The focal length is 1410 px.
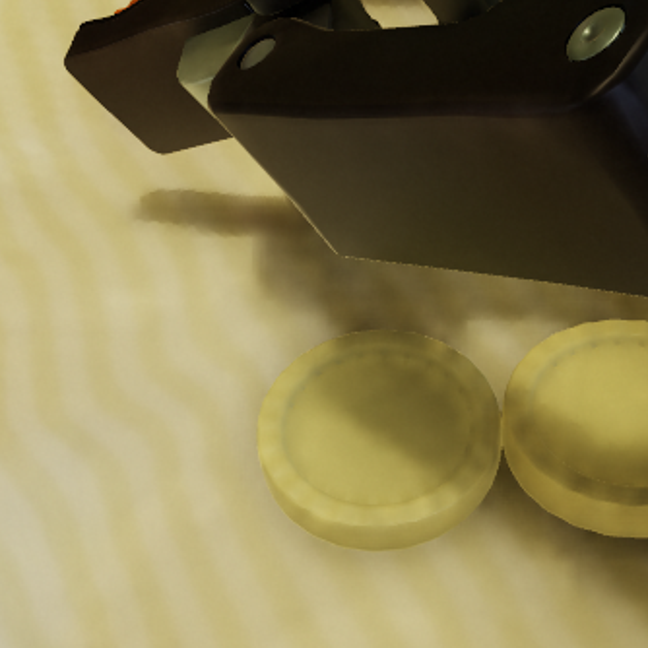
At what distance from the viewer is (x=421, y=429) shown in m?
0.188

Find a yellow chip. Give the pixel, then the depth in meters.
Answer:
[627,464], 0.179 meters

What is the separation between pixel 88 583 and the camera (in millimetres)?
189

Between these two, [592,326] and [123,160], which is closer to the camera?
[592,326]

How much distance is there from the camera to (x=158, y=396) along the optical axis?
0.199 metres

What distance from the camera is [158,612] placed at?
0.606 feet

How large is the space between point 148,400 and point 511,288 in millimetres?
55

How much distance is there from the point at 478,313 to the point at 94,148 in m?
0.074

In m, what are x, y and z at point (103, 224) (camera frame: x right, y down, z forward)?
(-0.035, -0.016, 0.222)

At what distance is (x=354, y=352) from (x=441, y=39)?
0.069 meters

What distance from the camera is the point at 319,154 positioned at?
0.485ft

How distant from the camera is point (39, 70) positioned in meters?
0.252

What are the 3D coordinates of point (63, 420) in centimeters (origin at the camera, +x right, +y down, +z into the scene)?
(-3.7, 1.4, 19.9)

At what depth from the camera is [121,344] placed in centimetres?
20.4

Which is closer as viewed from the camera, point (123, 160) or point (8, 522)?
point (8, 522)

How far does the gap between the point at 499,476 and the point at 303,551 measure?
0.090 feet

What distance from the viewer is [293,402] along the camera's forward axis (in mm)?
191
